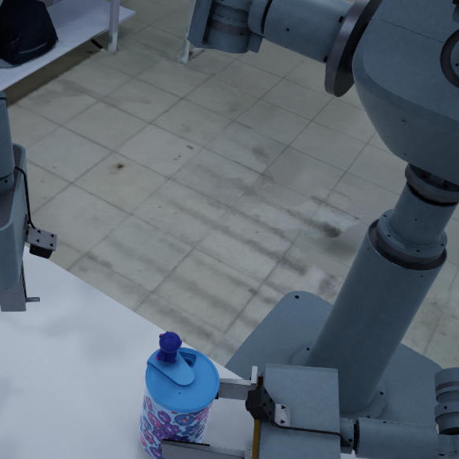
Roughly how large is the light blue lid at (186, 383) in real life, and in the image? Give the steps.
Physical span ≈ 8.1 cm
Endpoints: (150, 356), (211, 402)
Span in the image = √((211 - 150)² + (402 - 356)²) = 76 px
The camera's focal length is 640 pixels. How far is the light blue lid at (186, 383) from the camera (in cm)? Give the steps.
Depth = focal length · physical span / span in the image = 640 · 8.1 / 76 = 68.2 cm
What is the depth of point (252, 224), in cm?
261.4
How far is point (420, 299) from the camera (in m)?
1.324
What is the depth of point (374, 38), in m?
0.840
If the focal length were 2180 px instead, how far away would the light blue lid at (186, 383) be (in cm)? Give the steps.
Depth = focal length · physical span / span in the image = 2180 · 8.1 / 76 = 232.3 cm
